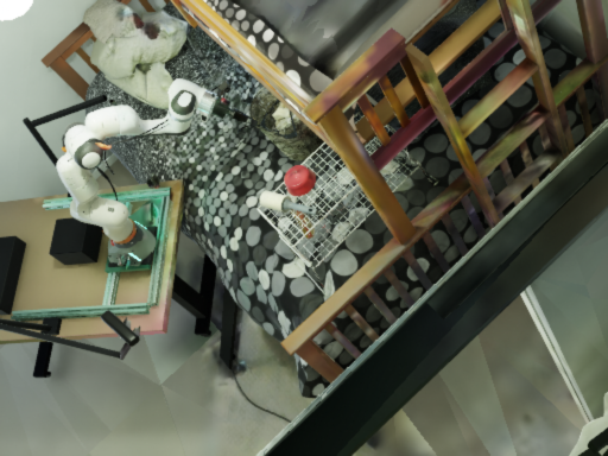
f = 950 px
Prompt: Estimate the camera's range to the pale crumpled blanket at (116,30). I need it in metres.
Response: 4.41

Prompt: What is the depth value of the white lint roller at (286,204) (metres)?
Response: 3.41

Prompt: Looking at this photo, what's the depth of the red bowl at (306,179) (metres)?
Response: 3.43

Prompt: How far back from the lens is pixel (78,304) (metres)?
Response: 4.07

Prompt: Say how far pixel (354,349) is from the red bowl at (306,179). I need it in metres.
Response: 0.77

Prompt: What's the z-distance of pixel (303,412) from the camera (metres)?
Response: 2.11

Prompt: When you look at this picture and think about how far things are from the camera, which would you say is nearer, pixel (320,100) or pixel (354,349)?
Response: pixel (320,100)

